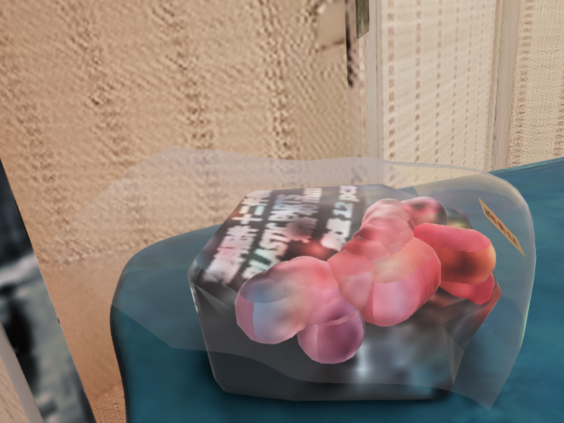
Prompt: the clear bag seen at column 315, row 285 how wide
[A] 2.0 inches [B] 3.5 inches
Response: B

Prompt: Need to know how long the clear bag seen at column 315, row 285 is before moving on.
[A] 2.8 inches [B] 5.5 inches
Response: B

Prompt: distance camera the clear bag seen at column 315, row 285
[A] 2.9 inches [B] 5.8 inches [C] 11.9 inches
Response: B

